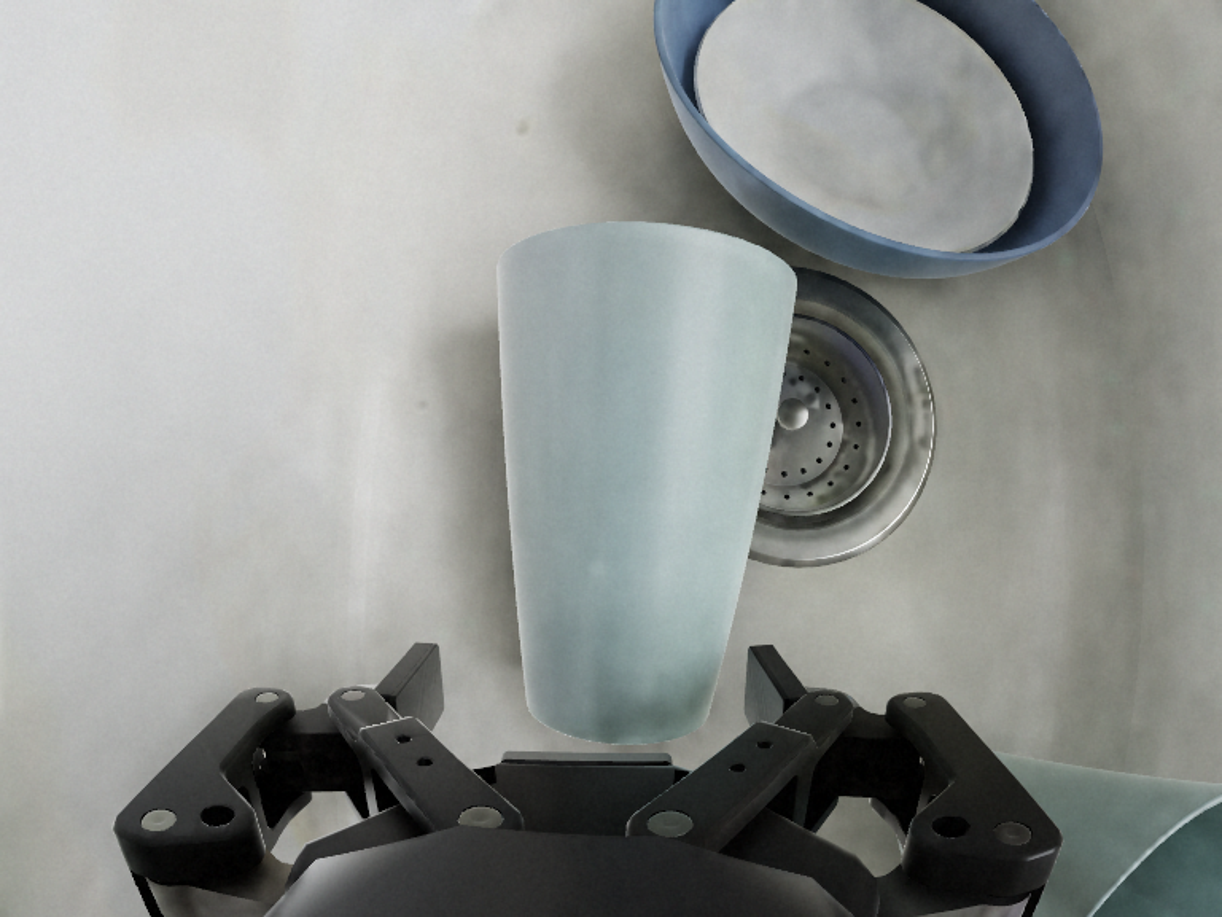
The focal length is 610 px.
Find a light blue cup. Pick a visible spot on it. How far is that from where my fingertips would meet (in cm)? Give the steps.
Where the fingertips would meet: at (594, 662), depth ≈ 17.3 cm
Light blue cup: at (611, 631), depth ≈ 14.3 cm
Forward = object depth − fingertip depth = 14.3 − 17.3 = -3.0 cm
Right of the fingertips ≈ 0.5 cm
Down from the fingertips ≈ -1.9 cm
Straight-line distance = √(forward² + right² + down²) = √((-3.0)² + 0.5² + (-1.9)²) = 3.6 cm
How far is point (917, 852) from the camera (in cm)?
6.5
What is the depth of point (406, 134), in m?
0.219
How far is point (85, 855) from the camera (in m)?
0.084
